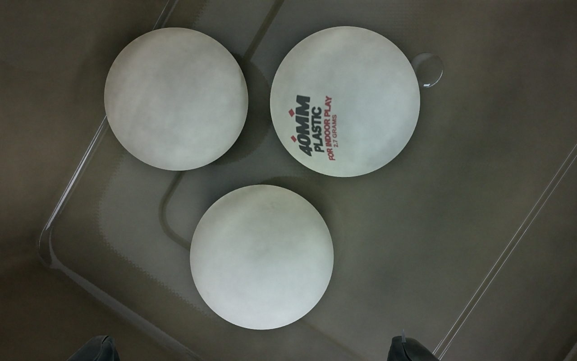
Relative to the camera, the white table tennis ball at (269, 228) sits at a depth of 0.152 m.
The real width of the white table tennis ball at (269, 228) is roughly 0.038 m.
